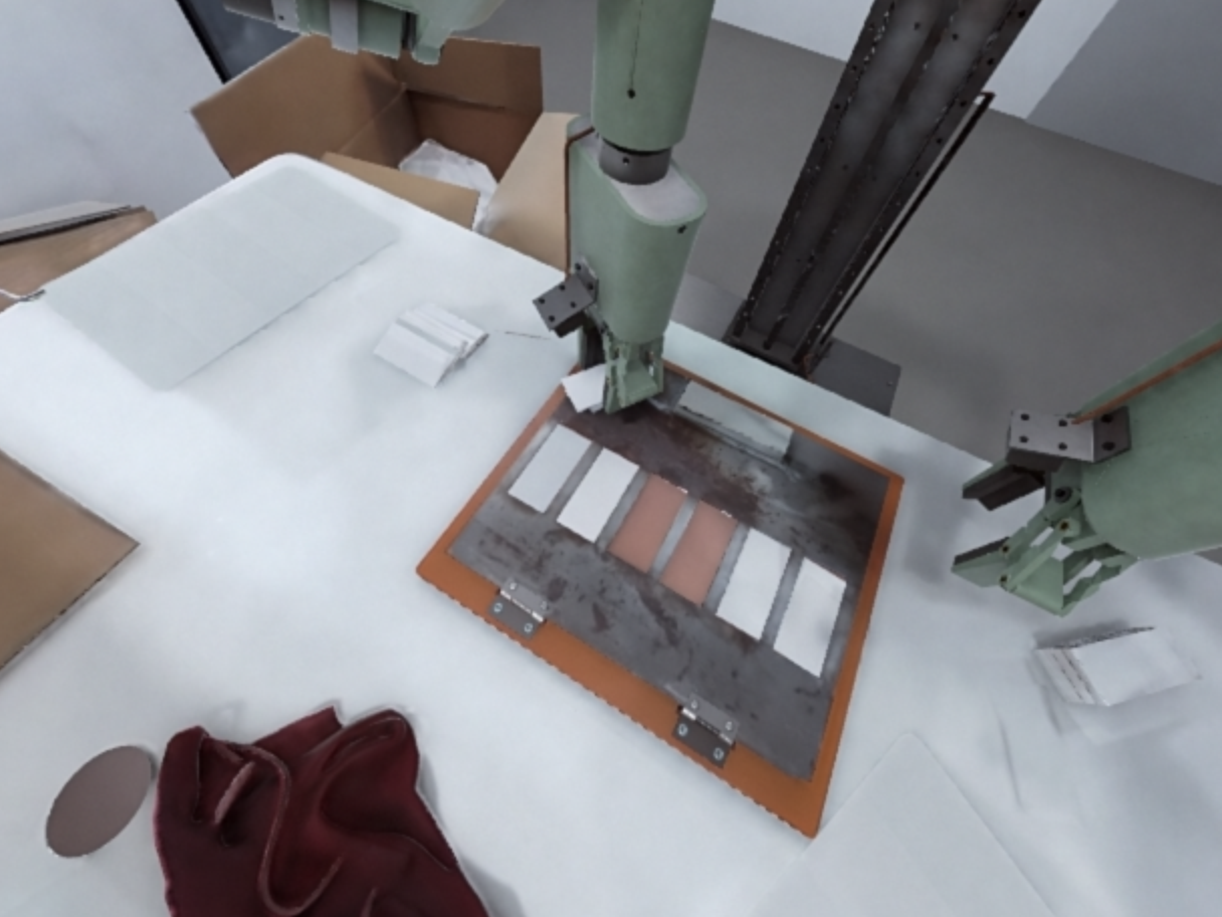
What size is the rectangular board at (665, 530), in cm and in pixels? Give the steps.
Real span ≈ 30.8 cm
Edge pixels: (520, 434), (860, 660)
Span in pixels = √((860 - 520)² + (660 - 434)²) = 408 px
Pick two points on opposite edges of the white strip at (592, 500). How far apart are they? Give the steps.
Real span ≈ 7.4 cm
Edge pixels: (574, 532), (620, 456)
Span in pixels = √((620 - 574)² + (532 - 456)²) = 89 px
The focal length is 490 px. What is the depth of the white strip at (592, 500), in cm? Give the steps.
Distance = focal length · real span / span in pixels = 490 · 7.4 / 89 = 40.7 cm
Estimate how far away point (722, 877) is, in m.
0.291
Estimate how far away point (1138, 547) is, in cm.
22.8
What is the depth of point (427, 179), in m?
0.753
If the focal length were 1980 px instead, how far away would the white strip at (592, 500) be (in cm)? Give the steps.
Distance = focal length · real span / span in pixels = 1980 · 7.4 / 89 = 164.6 cm
